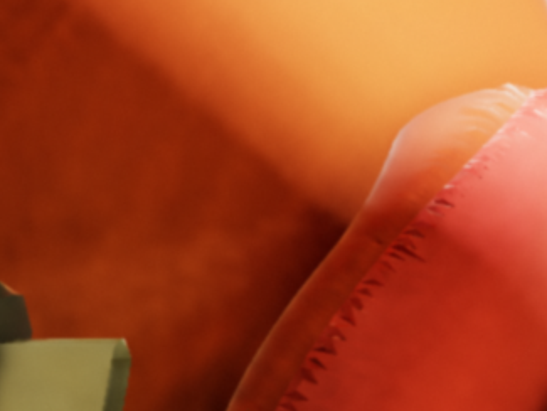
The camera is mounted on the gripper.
> Can you tell how far the point at (157, 248) is from the camera in cm?
14.9 centimeters.
> Has the point at (42, 54) got more than 30 centimeters of space between it and the camera? Write 1 for yes and 0 for no.
0
> What's the camera's distance to the point at (157, 368) in cm?
15.3 centimeters.
